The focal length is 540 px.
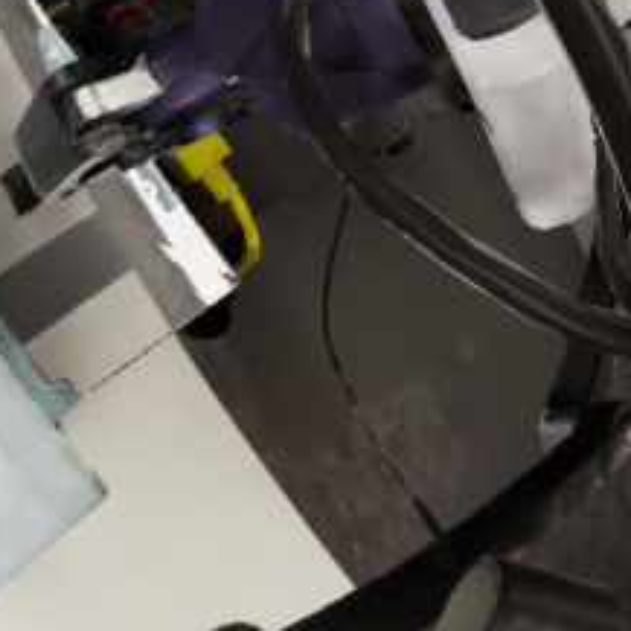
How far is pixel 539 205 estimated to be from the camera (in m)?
0.116

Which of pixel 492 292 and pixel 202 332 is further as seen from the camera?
pixel 202 332

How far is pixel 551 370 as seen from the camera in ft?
5.929

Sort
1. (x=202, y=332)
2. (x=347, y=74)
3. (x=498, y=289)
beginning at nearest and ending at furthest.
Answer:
(x=498, y=289) < (x=347, y=74) < (x=202, y=332)

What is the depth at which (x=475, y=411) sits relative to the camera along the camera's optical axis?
5.211ft

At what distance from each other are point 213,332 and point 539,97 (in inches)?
21.52

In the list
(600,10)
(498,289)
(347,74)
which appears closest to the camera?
(600,10)

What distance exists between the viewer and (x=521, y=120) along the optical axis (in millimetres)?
89

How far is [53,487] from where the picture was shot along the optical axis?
0.152 metres

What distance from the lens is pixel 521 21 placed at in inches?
3.20

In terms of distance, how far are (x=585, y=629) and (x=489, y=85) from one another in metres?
0.103

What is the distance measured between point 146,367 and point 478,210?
1.523 metres

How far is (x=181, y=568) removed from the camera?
1.198 ft

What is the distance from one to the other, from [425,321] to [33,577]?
1.320 meters

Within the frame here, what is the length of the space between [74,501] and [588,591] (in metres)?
0.147

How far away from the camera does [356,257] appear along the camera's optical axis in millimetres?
1415

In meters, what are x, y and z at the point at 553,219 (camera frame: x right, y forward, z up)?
(0.061, 0.125, 0.022)

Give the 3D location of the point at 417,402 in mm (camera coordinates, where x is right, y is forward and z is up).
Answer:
(284, 1473, -246)

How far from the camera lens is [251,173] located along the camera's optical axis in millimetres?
400

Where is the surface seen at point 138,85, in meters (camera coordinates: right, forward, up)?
(-0.049, 0.133, 0.063)

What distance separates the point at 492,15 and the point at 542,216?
0.179 ft

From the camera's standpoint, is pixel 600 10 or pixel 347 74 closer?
pixel 600 10

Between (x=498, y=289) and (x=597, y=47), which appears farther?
(x=498, y=289)
